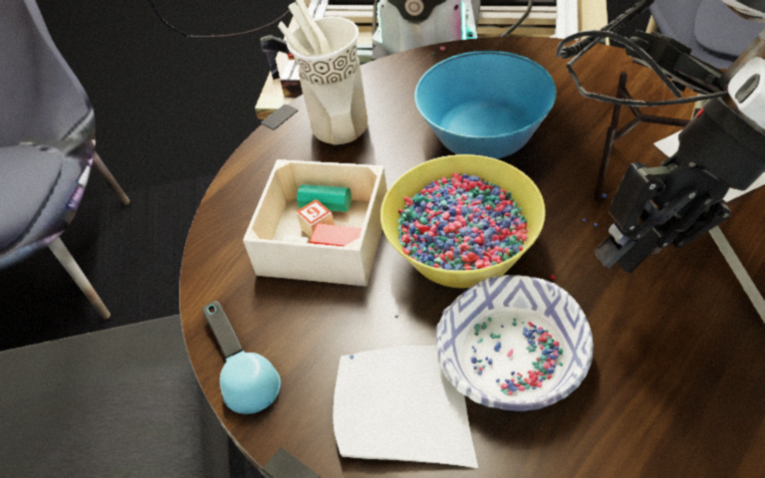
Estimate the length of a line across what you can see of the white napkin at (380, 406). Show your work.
Physical size ≈ 12.8 cm
Edges: (333, 406), (465, 406)
Size in pixels = 465 - 333 = 132 px
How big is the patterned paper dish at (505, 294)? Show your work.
Physical size ≈ 14.9 cm
Edges: (436, 343), (592, 343)
Size in pixels = 592 - 436 = 156 px
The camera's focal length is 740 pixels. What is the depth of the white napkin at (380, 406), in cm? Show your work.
Depth = focal length * physical size / size in pixels = 740 * 12.8 / 132 = 71.8 cm
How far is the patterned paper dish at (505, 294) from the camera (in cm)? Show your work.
Depth = focal length * physical size / size in pixels = 740 * 14.9 / 156 = 70.7 cm
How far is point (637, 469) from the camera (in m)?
0.662
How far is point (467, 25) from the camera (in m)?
1.309
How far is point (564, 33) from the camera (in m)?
1.326
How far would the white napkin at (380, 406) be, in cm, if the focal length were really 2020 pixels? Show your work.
Depth = focal length * physical size / size in pixels = 2020 * 12.8 / 132 = 195.9 cm
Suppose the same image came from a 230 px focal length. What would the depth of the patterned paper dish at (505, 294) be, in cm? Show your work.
Depth = focal length * physical size / size in pixels = 230 * 14.9 / 156 = 22.0 cm
